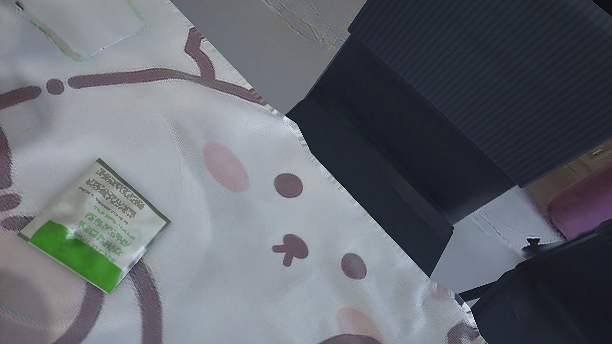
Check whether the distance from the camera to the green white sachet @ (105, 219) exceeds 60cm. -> No.
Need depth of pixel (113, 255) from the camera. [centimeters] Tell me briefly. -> Roughly 29.7cm from the viewpoint.
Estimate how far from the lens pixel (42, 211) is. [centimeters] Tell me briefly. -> Pixel (42, 211) sits about 29.9cm away.
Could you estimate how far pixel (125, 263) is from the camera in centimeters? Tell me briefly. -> It's about 30.0cm away.
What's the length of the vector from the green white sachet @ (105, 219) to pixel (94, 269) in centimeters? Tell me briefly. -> Estimated: 3.3cm.
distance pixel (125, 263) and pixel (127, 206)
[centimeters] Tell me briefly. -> I get 4.1cm.
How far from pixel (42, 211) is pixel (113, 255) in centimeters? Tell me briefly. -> The distance is about 5.6cm.
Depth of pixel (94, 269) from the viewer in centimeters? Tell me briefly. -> About 29.1cm from the camera.
